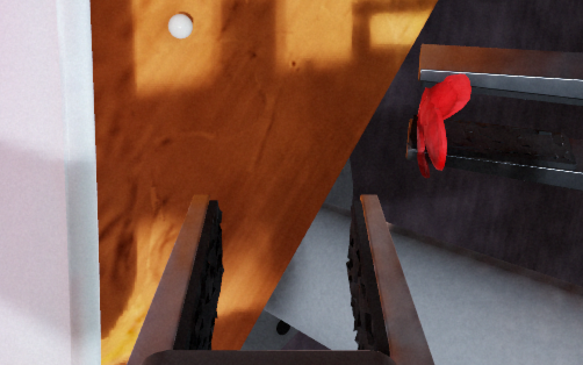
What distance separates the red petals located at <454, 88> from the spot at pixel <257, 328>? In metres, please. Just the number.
0.838
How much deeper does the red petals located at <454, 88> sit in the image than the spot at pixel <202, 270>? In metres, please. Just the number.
0.050
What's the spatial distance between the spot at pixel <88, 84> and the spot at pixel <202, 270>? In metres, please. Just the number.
0.084
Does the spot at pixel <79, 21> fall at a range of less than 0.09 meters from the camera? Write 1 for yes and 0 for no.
0
